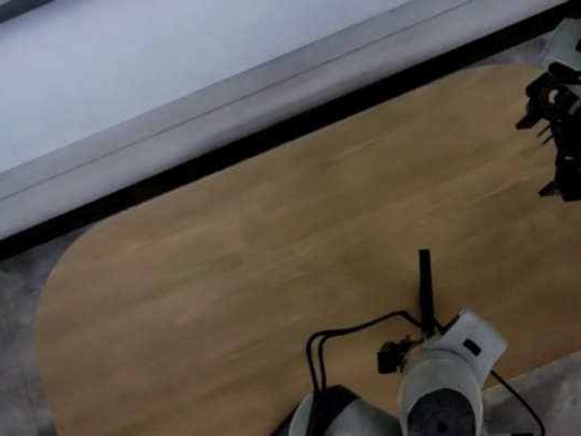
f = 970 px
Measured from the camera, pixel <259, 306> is 152 cm away.
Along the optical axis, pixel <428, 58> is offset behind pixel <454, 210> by 47 cm.
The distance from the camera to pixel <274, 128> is 200 cm.
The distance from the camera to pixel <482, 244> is 151 cm.
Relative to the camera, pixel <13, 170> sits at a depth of 173 cm.
